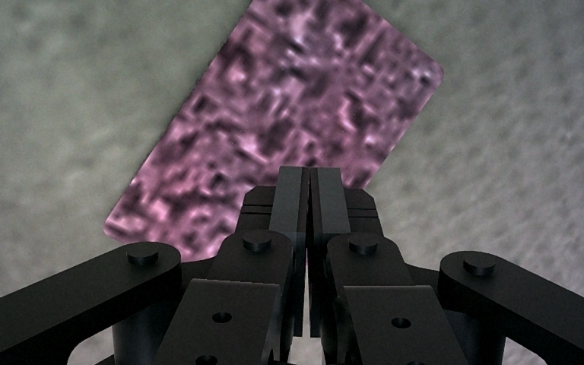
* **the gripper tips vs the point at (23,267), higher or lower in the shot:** higher
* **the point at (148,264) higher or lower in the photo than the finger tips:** lower
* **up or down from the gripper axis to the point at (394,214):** down
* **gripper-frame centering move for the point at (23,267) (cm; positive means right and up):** (-7.3, -2.1)
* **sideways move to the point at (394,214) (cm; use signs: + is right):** 2.6
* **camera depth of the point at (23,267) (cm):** 17.6
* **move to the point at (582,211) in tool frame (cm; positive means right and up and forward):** (9.3, -3.1, 7.5)
